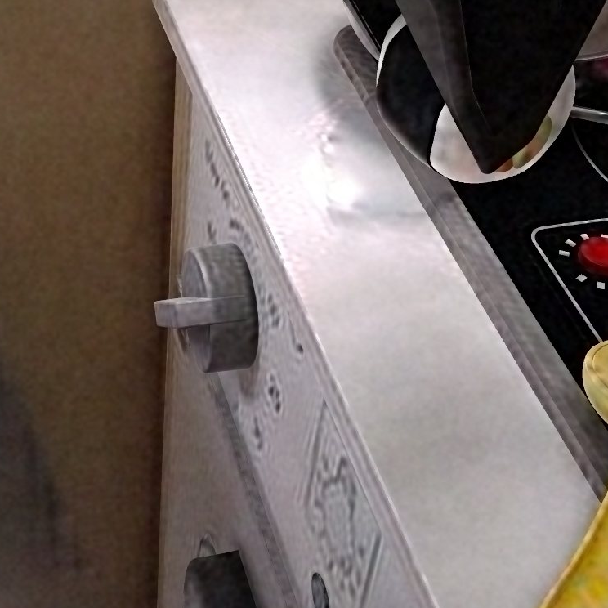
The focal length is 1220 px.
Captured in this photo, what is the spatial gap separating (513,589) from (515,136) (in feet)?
0.280

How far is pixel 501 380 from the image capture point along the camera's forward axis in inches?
10.66

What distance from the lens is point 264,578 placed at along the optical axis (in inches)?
14.72

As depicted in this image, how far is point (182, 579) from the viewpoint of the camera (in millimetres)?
526

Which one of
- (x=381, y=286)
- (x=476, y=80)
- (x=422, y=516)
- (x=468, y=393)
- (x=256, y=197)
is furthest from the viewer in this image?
(x=256, y=197)

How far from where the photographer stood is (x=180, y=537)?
20.38 inches

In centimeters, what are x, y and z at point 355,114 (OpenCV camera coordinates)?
(1.5, -5.3, 34.3)

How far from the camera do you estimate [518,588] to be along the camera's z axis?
23.0 cm

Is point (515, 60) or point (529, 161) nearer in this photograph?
point (515, 60)

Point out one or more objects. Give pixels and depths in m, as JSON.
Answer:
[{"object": "oven knob", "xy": [230, 307], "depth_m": 0.350}]

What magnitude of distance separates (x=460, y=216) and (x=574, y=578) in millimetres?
107

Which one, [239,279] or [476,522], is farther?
[239,279]

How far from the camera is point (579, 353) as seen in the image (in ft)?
0.898

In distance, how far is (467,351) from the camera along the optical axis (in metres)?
0.276

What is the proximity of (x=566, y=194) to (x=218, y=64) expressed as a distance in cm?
10.9

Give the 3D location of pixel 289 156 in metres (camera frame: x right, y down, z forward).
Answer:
(-0.004, -0.039, 0.326)

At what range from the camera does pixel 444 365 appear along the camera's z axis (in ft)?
0.894

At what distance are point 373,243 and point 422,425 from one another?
60 mm
